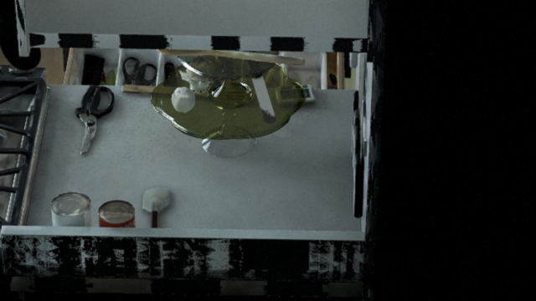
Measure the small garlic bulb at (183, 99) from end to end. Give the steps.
Real size ≈ 5.0 cm
Edges: (183, 86), (183, 111)
Size in pixels = 111 − 86 = 25 px
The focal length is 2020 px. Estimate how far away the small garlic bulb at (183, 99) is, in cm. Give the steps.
Depth = focal length × real size ÷ size in pixels = 2020 × 5.0 ÷ 25 = 404.0 cm
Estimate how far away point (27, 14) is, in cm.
350.5
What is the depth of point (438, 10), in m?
3.494
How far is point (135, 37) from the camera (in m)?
3.507
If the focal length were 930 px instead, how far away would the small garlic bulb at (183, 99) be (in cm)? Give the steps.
Depth = focal length × real size ÷ size in pixels = 930 × 5.0 ÷ 25 = 186.0 cm
